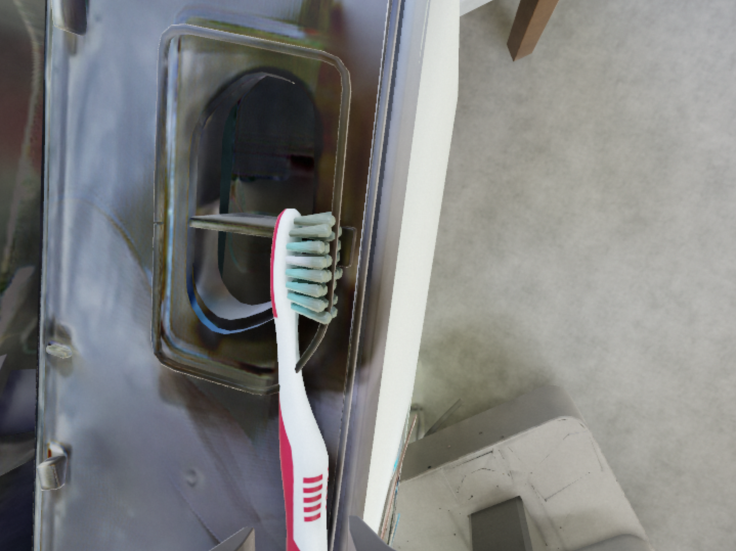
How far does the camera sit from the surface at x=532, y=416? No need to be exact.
1.17 m.
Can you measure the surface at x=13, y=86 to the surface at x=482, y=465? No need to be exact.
1.06 m.
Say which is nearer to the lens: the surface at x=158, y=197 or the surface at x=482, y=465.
The surface at x=158, y=197.
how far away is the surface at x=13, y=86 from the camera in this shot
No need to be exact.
0.43 m.
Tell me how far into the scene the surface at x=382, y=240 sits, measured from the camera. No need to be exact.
0.15 m.
